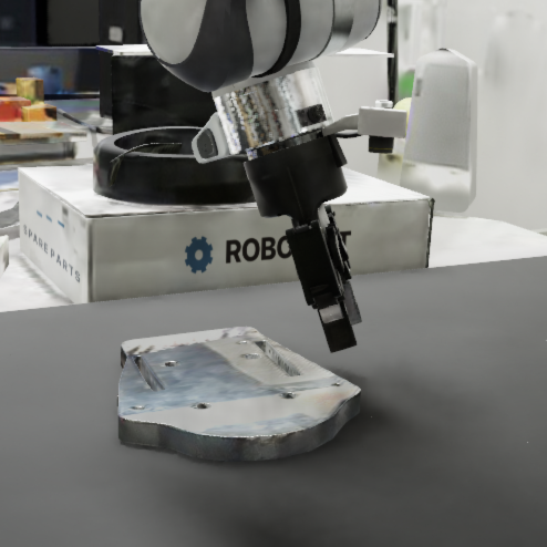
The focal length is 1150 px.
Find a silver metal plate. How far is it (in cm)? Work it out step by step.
Location: (241, 374)
Opposite edges: (117, 394), (360, 394)
Size in pixels = 360 − 117 = 243 px
Real size ≈ 18.7 cm
Depth = focal length × real size / size in pixels = 1150 × 18.7 / 243 = 88.5 cm
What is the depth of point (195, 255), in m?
1.252
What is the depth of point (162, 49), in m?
0.773
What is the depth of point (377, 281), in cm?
132.0
